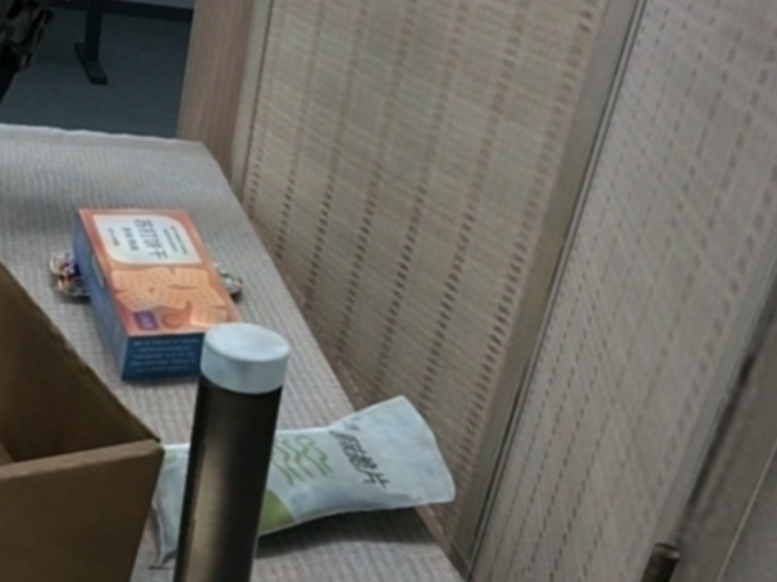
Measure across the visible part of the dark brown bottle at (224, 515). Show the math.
Real size: about 3.9 cm
Edges: (181, 508), (259, 521)
Size in pixels = sqrt((259 - 181)^2 + (521 - 508)^2) = 79 px
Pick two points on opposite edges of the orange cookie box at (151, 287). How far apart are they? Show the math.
Real size: about 10.6 cm
Edges: (95, 309), (213, 264)
Size in pixels = sqrt((213 - 95)^2 + (309 - 264)^2) = 126 px
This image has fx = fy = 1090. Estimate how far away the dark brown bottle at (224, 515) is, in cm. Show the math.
Depth = focal length * real size / size in pixels = 1090 * 3.9 / 79 = 53.8 cm
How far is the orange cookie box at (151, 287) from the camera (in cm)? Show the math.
Depth = focal length * real size / size in pixels = 1090 * 10.6 / 126 = 91.7 cm
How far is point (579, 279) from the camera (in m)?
0.88
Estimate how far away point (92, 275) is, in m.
0.89
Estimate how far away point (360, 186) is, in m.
1.18
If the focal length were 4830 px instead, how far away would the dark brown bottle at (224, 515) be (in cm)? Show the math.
Depth = focal length * real size / size in pixels = 4830 * 3.9 / 79 = 238.4 cm
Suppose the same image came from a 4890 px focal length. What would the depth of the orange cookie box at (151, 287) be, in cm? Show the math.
Depth = focal length * real size / size in pixels = 4890 * 10.6 / 126 = 411.4 cm
